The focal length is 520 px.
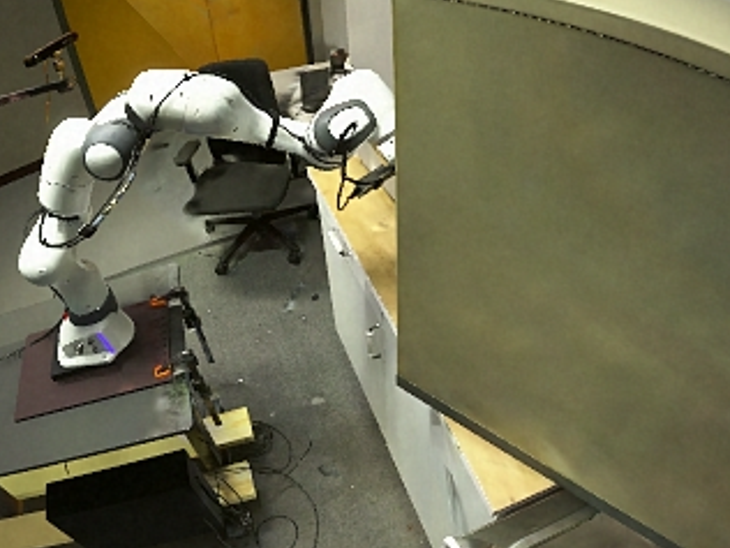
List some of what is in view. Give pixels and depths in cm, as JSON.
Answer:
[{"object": "office chair", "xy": [264, 176], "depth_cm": 249.0}]

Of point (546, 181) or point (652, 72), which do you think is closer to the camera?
point (652, 72)

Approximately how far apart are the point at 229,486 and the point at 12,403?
0.80 m

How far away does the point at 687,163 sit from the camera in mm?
433

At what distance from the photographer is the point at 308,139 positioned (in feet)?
3.00

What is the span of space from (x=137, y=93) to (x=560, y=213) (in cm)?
67.4

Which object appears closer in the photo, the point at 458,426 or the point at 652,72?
the point at 652,72

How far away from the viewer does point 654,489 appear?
68.8 centimetres

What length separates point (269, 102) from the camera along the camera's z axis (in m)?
2.33

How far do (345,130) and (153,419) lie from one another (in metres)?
0.78

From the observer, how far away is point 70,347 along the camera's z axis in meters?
1.16

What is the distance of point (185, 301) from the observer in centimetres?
138.1

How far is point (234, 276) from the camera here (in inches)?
104.76

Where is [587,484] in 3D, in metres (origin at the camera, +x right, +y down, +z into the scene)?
(0.389, 0.354, 0.798)

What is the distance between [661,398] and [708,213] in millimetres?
277

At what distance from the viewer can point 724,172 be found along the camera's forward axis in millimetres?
409

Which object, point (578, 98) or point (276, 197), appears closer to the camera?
point (578, 98)

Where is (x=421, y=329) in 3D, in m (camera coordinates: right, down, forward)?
(0.096, 0.093, 0.879)
